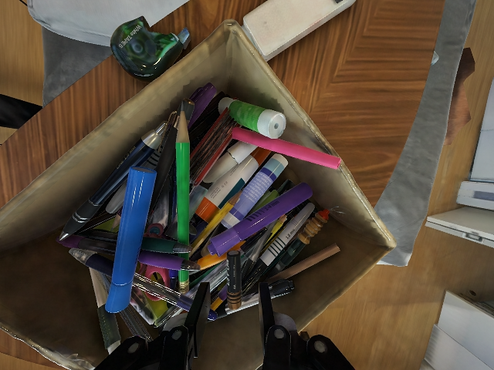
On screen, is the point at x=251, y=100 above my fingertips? Yep.
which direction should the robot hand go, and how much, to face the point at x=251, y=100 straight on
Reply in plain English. I'd say 14 millimetres right and 157 millimetres up.
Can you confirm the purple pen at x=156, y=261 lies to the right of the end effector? Nope.
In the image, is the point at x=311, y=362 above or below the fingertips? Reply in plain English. The point at x=311, y=362 appears below the fingertips in the image.
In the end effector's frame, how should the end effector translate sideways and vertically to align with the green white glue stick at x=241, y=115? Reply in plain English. The gripper should go 5 millimetres right and 139 millimetres up.
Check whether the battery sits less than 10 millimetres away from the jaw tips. Nope.
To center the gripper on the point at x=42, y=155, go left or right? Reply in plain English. From what I can see, left.
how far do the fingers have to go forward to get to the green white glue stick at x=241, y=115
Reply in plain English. That'd be 29 millimetres.
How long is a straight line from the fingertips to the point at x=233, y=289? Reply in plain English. About 23 millimetres straight-line.
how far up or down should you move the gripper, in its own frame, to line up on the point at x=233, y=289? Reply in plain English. In the gripper's own frame, the vertical correction needed to align with the point at x=233, y=289 is 12 millimetres down.
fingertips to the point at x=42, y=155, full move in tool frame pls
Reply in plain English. The fingertips will meet the point at x=42, y=155 after a gripper-frame move of 209 millimetres left, 107 millimetres up and 67 millimetres forward.
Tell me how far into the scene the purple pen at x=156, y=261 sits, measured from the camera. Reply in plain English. I'd estimate 151 millimetres.
